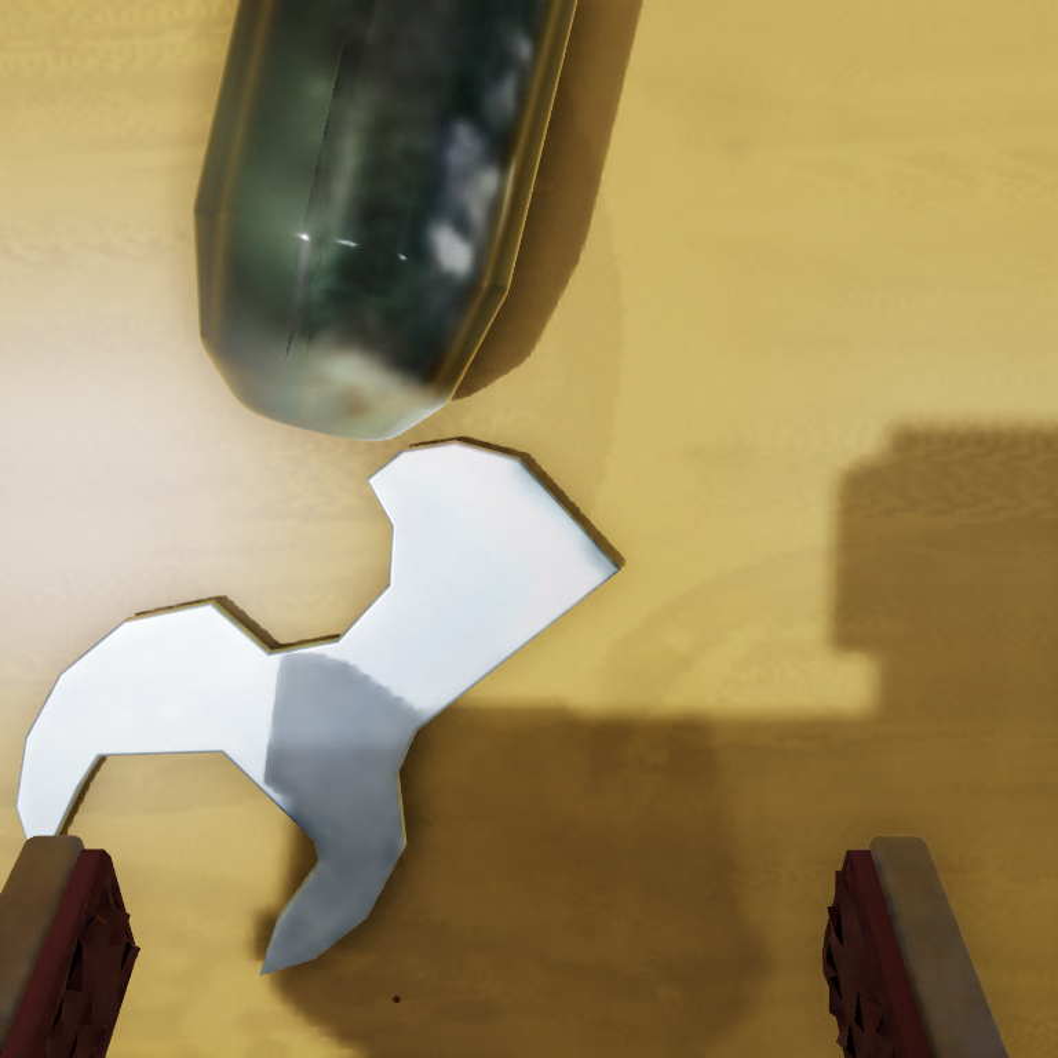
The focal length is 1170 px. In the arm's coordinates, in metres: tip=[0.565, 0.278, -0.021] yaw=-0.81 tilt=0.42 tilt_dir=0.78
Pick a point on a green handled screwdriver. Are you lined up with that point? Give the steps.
Green handled screwdriver: pixel (431, 153)
Going straight down, the gripper lands at: (492, 754)
Gap right in the picture ~ -0.004 m
Gap up in the picture ~ 0.071 m
Picture right, in the arm's axes = (cos(yaw), sin(yaw)) = (cos(-0.81), sin(-0.81)) = (0.689, -0.724)
Picture up, in the arm's axes = (-sin(yaw), cos(yaw)) = (0.724, 0.689)
Move = gap right * picture right + gap up * picture up = -0.004 * (0.689, -0.724) + 0.071 * (0.724, 0.689) = (0.049, 0.052) m
Target = tip + move = (0.565, 0.278) + (0.049, 0.052) = (0.614, 0.330) m
Distance to move = sqrt(0.049**2 + 0.052**2) = 0.071 m
Lined up (within 0.02 m)? 0.071 >= 0.02, so no
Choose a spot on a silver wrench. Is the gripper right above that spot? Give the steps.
Silver wrench: pixel (190, 683)
Going straight down, the gripper lands at: (492, 754)
Gap right in the picture ~ -0.038 m
Gap up in the picture ~ 0.010 m
Picture right, in the arm's axes = (cos(yaw), sin(yaw)) = (cos(-0.81), sin(-0.81)) = (0.689, -0.724)
Picture up, in the arm's axes = (-sin(yaw), cos(yaw)) = (0.724, 0.689)
Move = gap right * picture right + gap up * picture up = -0.038 * (0.689, -0.724) + 0.010 * (0.724, 0.689) = (-0.019, 0.034) m
Target = tip + move = (0.565, 0.278) + (-0.019, 0.034) = (0.546, 0.312) m
Distance to move = sqrt((-0.019)**2 + 0.034**2) = 0.039 m
Lined up (within 0.02 m)? 0.039 >= 0.02, so no
